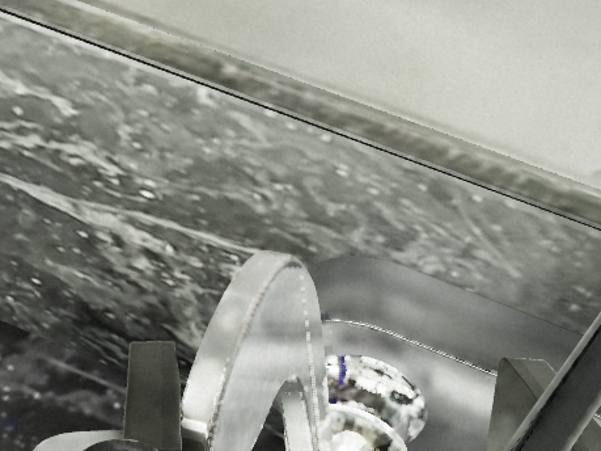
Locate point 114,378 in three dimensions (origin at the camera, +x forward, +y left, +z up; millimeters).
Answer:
(322, 57, -47)

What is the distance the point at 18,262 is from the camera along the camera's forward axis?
30.4 centimetres

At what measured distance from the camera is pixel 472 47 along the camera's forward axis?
0.27 meters

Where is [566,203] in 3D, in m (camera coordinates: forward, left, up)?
(0.239, -0.057, 0.005)

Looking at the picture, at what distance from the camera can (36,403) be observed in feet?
1.01

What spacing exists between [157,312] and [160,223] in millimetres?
35

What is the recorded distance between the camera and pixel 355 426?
0.794 ft

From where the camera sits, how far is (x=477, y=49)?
274 millimetres

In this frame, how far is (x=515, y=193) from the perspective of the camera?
238 millimetres

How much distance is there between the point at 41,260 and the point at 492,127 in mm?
132

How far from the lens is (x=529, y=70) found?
0.27m

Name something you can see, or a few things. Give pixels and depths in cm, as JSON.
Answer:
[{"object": "tap lever handle", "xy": [248, 323], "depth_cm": 14.9}]

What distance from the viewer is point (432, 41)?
273mm

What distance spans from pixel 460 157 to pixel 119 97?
8.0cm
